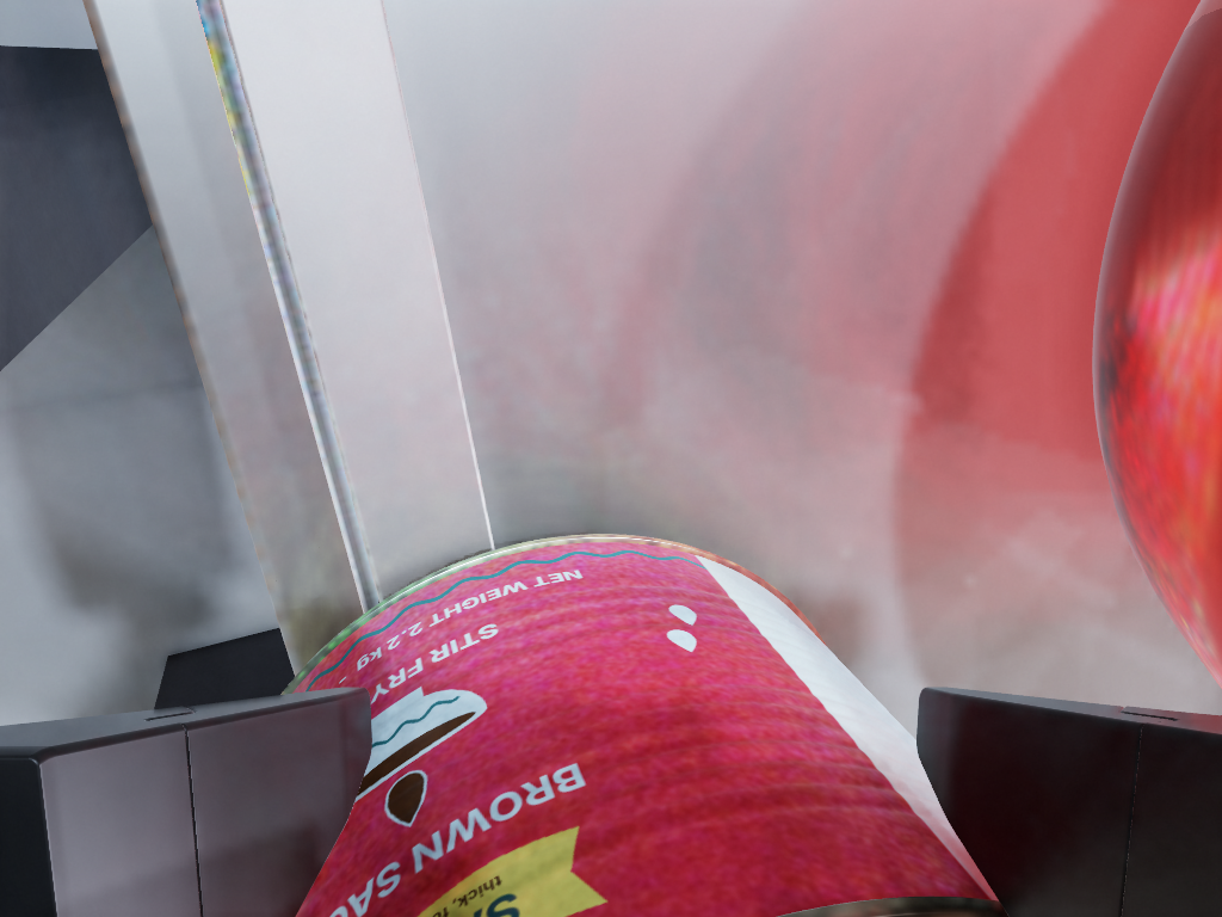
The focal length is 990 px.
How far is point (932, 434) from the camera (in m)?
0.268
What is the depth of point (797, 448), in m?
0.259
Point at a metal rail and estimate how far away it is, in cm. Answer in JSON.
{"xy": [314, 235], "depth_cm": 19.1}
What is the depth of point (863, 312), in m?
0.249
